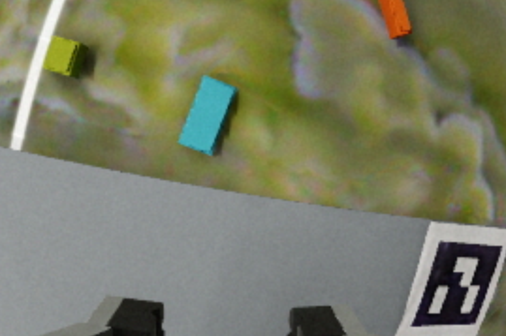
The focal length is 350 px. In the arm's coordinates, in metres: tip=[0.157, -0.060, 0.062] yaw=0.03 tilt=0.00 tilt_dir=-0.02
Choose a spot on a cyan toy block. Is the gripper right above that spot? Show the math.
Cyan toy block: pixel (209, 96)
Going straight down, the gripper lands at: (226, 241)
Offset right in the picture: about -0.010 m
Offset up in the picture: about 0.065 m
Picture right, in the arm's axes = (cos(yaw), sin(yaw)) = (cos(0.03), sin(0.03)) = (1.000, 0.030)
Picture up, in the arm's axes = (-sin(yaw), cos(yaw)) = (-0.030, 1.000)
Move = offset right * picture right + offset up * picture up = -0.010 * (1.000, 0.030) + 0.065 * (-0.030, 1.000) = (-0.012, 0.065) m
New position = tip + move = (0.157, -0.060) + (-0.012, 0.065) = (0.145, 0.005) m
Distance to move = sqrt((-0.012)^2 + 0.065^2) = 0.066 m
Lined up (within 0.02 m)? 0.066 >= 0.02, so no
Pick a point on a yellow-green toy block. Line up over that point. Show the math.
Yellow-green toy block: pixel (59, 53)
Going straight down, the gripper lands at: (226, 241)
Offset right in the picture: about -0.079 m
Offset up in the picture: about 0.083 m
Picture right, in the arm's axes = (cos(yaw), sin(yaw)) = (cos(0.03), sin(0.03)) = (1.000, 0.030)
Picture up, in the arm's axes = (-sin(yaw), cos(yaw)) = (-0.030, 1.000)
Move = offset right * picture right + offset up * picture up = -0.079 * (1.000, 0.030) + 0.083 * (-0.030, 1.000) = (-0.081, 0.081) m
New position = tip + move = (0.157, -0.060) + (-0.081, 0.081) = (0.076, 0.021) m
Distance to move = sqrt((-0.081)^2 + 0.081^2) = 0.115 m
Lined up to begin with (within 0.02 m)? 0.115 >= 0.02, so no
